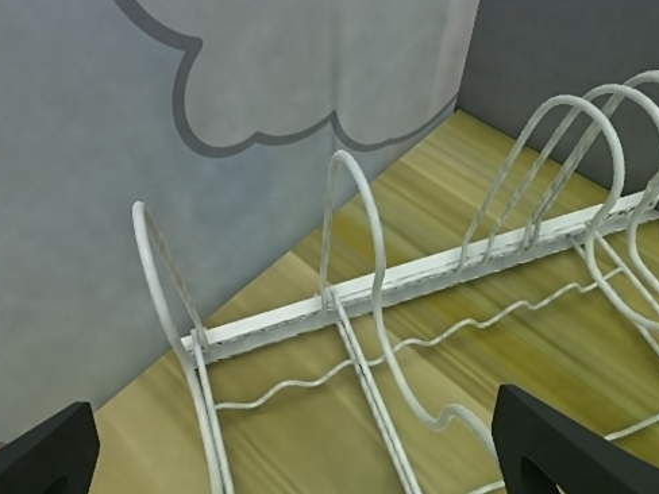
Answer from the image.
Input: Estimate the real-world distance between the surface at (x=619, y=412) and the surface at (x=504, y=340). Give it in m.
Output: 0.080 m.
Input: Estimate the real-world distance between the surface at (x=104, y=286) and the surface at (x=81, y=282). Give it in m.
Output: 0.015 m.
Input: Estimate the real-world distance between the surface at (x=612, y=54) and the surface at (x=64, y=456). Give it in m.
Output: 0.404 m.
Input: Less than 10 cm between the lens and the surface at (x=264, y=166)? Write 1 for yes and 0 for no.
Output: 0
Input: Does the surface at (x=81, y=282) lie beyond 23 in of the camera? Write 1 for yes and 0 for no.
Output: 0
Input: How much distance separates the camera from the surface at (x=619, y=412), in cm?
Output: 33.1 cm.
